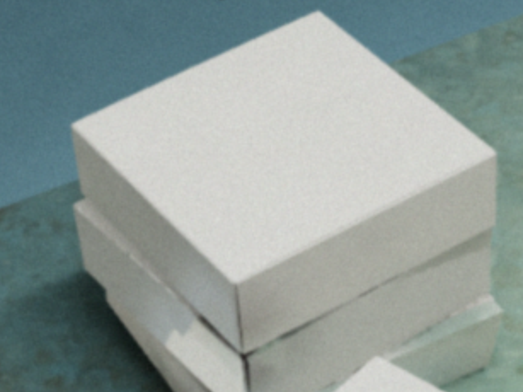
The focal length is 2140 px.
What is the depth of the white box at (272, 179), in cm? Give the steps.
True span ≈ 17.7 cm
Opposite edges: (138, 249), (430, 99)
Apparent span = √((430 - 138)² + (249 - 99)²) = 328 px
Distance from the camera = focal length × true span / apparent span = 2140 × 17.7 / 328 = 115.5 cm
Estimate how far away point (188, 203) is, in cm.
111.3
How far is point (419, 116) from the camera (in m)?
1.145
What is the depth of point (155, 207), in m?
1.115
